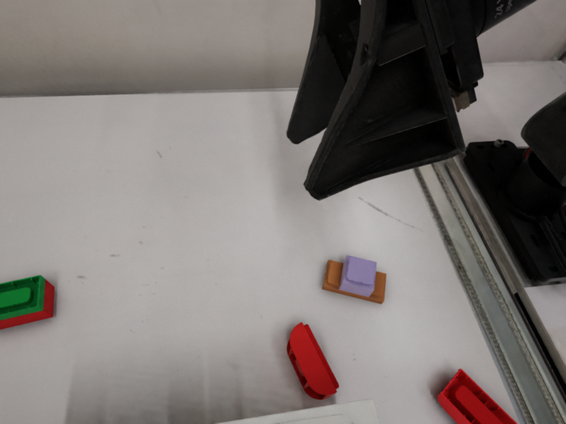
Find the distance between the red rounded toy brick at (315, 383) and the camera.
Depth: 298 millimeters.

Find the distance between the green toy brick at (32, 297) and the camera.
Depth: 326 millimeters.

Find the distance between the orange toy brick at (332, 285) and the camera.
Depth: 372 millimeters.

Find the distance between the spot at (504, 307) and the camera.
Depth: 410 millimeters.

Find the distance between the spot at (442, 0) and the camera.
Depth: 128 millimeters.

